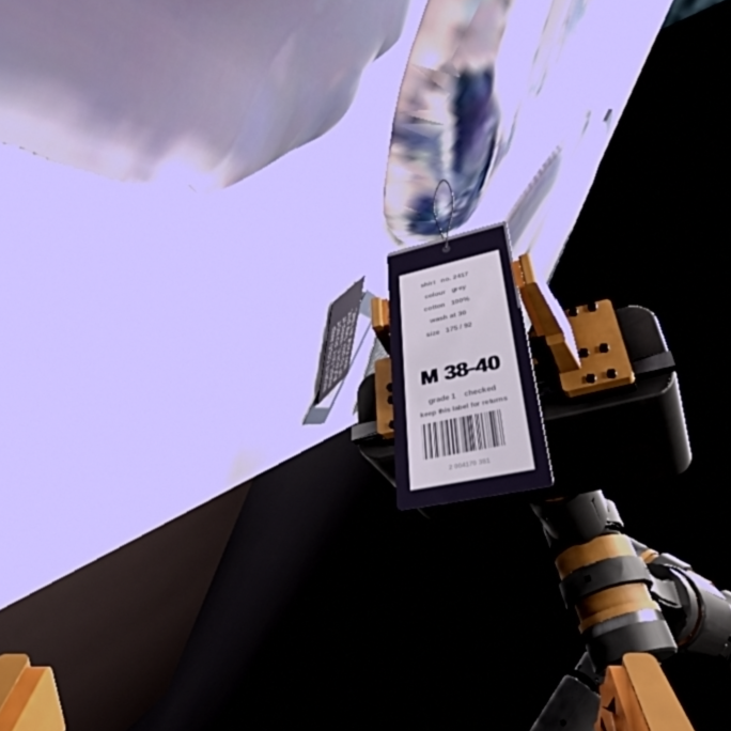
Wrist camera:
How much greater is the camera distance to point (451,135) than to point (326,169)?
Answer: 6 centimeters
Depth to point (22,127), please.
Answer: 19 centimeters
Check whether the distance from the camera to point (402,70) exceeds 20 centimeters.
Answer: yes
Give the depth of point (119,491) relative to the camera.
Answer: 34 centimeters
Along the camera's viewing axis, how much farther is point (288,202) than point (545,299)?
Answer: 12 centimeters
